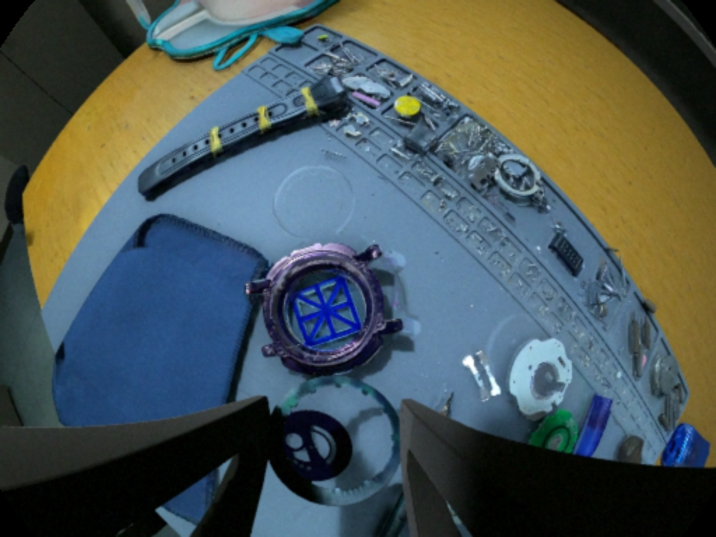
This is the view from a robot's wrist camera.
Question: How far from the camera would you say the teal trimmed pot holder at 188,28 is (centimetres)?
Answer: 16.6 centimetres

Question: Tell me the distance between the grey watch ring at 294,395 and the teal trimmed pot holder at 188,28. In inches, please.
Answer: 11.9 inches

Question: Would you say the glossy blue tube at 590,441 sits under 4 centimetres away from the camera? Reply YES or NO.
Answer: NO

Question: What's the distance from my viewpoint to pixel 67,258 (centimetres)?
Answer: 13.8 centimetres

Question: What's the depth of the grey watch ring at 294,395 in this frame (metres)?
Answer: 0.075 metres

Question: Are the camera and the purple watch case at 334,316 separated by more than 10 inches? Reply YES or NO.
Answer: NO

